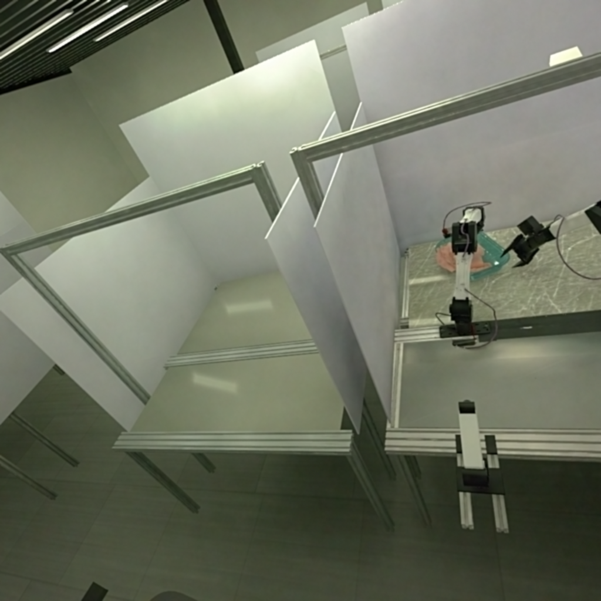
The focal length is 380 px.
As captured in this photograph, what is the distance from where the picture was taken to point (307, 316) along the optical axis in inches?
47.41

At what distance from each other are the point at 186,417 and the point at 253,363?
411mm

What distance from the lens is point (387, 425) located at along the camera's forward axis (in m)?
1.432

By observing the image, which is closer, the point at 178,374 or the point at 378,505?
the point at 378,505

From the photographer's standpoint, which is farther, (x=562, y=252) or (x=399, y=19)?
(x=562, y=252)

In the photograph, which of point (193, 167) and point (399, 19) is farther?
point (193, 167)

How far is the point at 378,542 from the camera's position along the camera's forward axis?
1.837 m

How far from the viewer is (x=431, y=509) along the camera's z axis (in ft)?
6.118

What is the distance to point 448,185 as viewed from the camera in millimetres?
2022

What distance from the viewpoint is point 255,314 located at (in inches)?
92.14

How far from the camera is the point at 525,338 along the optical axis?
4.945 feet

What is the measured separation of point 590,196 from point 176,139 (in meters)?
2.196

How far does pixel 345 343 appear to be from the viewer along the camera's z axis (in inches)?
60.44

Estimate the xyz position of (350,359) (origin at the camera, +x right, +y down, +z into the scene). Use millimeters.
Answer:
(204, 240, 1563)

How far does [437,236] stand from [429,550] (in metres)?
1.588

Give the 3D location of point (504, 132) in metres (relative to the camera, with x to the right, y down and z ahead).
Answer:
(0.957, -0.787, 1.805)

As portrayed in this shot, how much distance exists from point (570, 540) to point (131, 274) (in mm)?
2414

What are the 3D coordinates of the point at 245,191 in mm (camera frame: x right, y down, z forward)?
(-331, -659, 2316)

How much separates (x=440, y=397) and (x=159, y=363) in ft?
5.140

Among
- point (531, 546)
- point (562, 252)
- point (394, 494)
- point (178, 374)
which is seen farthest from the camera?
point (178, 374)

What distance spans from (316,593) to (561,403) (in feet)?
4.507

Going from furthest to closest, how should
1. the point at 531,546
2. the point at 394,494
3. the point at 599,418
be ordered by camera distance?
the point at 394,494 → the point at 531,546 → the point at 599,418

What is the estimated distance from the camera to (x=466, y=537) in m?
1.725
